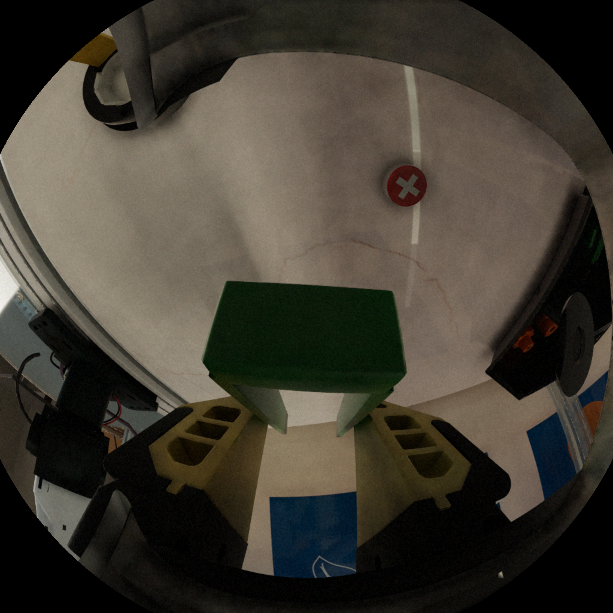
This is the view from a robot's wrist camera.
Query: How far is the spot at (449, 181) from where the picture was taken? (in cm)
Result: It's roughly 10.1 cm from the lens.
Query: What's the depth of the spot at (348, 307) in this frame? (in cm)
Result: Its depth is about 3.4 cm.
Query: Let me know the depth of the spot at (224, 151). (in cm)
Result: Roughly 8.8 cm from the viewpoint.
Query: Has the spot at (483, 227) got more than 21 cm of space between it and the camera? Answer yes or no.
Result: No
